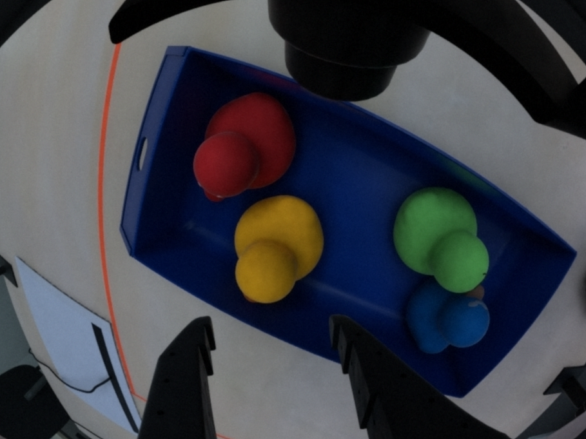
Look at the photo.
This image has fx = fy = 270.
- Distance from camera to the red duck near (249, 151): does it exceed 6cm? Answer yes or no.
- yes
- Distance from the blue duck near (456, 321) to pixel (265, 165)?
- 11cm
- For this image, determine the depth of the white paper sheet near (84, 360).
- 25cm
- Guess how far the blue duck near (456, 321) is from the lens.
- 10cm
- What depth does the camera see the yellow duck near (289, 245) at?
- 12cm
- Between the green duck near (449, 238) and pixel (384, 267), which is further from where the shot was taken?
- pixel (384, 267)
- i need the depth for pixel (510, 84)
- 1cm
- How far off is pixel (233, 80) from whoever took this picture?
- 12cm
